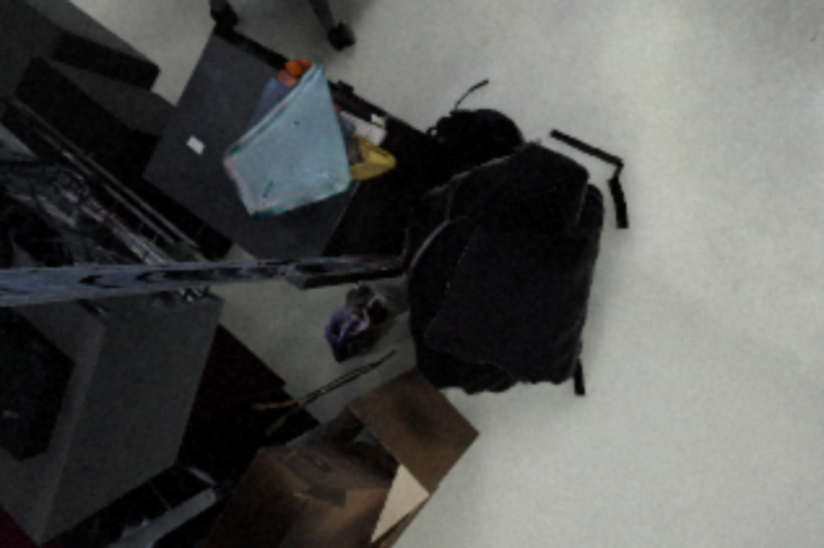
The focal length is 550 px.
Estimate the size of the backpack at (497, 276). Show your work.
Physical size ≈ 45.6 cm
Edges: (485, 391), (512, 153)
Size in the image = √((512 − 485)² + (391 − 153)²) = 240 px
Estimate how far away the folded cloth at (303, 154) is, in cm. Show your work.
Physical size ≈ 20.0 cm
Edges: (242, 201), (340, 126)
Size in the image = √((340 − 242)² + (201 − 126)²) = 123 px
Depth = focal length × physical size / size in the image = 550 × 20.0 / 123 = 89.4 cm
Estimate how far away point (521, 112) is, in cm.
129.4
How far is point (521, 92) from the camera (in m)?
1.296
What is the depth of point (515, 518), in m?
1.246
